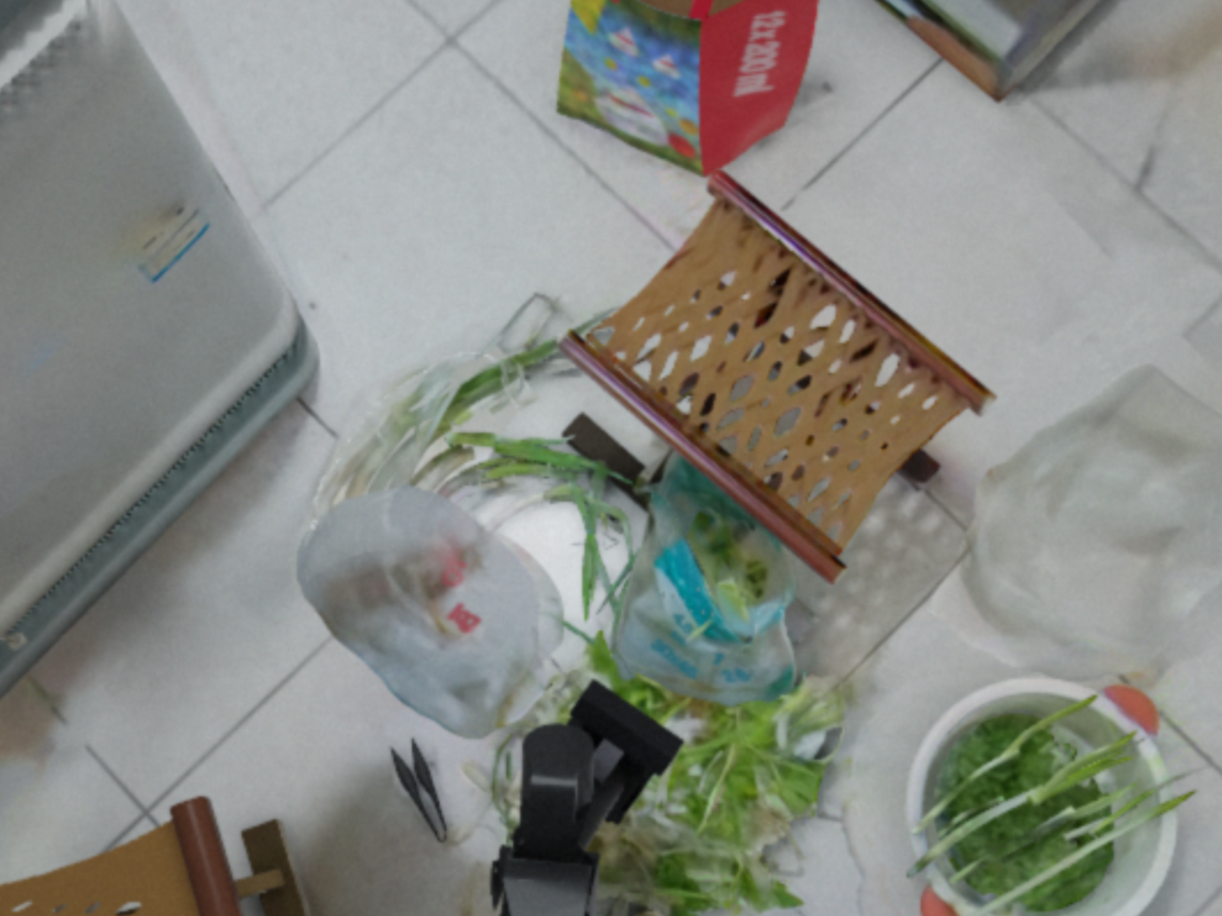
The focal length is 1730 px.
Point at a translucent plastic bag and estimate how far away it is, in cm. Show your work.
Pixel: (1071, 576)
Edges: (994, 656), (1206, 405)
Apparent size = √((1206 − 994)² + (656 − 405)²) = 329 px
Real size ≈ 34.8 cm
Distance from the camera = focal length × real size / apparent size = 1730 × 34.8 / 329 = 183.0 cm
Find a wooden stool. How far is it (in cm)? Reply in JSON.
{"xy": [162, 880], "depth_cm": 145.9}
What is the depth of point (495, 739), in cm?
178.4
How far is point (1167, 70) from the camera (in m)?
1.921
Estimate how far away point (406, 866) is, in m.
1.759
